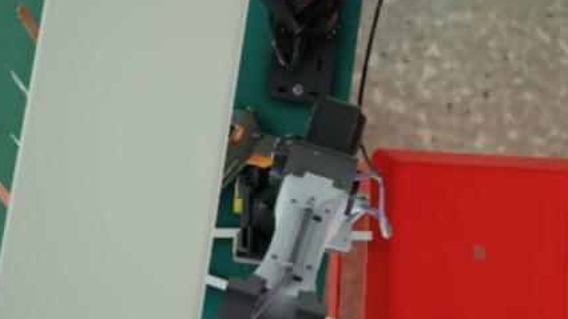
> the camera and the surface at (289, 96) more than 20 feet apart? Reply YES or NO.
NO.
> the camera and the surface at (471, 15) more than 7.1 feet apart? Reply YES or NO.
YES.
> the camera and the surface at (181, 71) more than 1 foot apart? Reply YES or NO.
YES.
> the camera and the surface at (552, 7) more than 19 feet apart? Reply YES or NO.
NO.
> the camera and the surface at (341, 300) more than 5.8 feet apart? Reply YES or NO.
YES.
